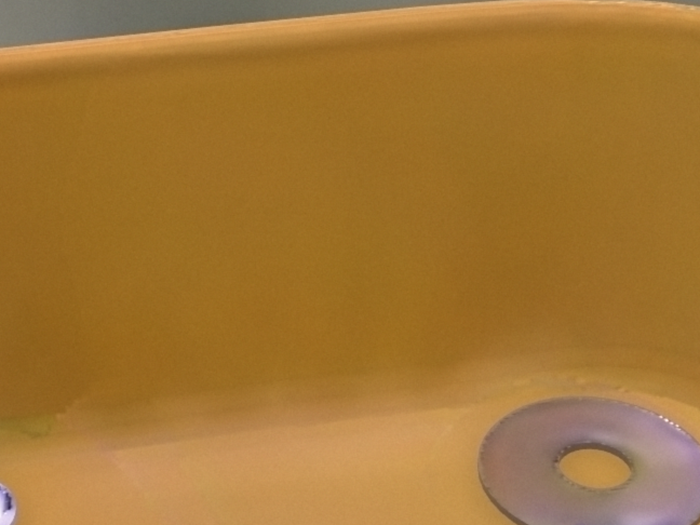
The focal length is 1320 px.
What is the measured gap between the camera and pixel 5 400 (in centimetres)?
19.5

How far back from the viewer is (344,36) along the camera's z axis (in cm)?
18.3

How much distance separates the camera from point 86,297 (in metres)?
0.191

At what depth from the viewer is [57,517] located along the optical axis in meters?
0.186

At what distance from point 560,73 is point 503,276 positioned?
32mm

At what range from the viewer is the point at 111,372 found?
0.196 m

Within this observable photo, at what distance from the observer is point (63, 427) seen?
0.649 feet

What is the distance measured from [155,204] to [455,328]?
0.050 meters

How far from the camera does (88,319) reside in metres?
0.192

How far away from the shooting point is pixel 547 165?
19.6 cm

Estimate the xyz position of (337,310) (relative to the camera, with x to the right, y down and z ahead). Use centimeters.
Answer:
(-0.2, 0.7, 19.9)

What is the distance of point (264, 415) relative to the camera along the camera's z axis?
0.202 meters

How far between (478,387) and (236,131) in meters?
0.056

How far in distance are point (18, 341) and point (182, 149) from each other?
37 mm

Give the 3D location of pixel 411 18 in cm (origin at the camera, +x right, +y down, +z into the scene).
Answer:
(0.9, -3.4, 18.4)

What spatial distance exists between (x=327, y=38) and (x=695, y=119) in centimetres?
5.4

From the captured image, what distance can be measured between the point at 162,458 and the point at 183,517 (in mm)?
14

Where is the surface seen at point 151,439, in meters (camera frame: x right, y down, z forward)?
(-0.030, 0.027, 0.199)
